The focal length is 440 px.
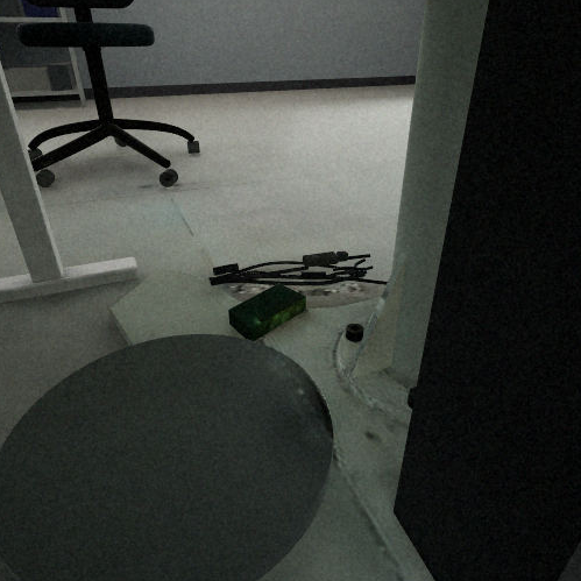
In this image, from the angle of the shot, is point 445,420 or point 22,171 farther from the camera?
point 22,171

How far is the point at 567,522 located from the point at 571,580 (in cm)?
5.4

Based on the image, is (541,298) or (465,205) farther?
(465,205)

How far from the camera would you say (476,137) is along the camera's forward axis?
0.238 meters

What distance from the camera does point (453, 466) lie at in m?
0.313

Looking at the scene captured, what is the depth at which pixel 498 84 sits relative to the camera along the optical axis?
0.218 metres

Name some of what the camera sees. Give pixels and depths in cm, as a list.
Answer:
- chair (107, 35): 135.2 cm

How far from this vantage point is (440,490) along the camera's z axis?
1.098 ft

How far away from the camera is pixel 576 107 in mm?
183

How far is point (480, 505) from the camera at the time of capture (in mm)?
291

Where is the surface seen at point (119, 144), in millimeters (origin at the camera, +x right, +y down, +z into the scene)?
(-753, -641, 1929)

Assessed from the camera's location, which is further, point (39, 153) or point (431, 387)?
point (39, 153)

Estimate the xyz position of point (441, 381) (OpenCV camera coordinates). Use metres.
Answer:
(0.108, 0.065, 0.308)

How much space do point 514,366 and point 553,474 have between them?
58 mm

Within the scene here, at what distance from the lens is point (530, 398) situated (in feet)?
0.768

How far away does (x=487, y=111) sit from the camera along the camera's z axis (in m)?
0.228

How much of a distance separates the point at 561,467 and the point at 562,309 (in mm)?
84

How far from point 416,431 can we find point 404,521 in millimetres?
111
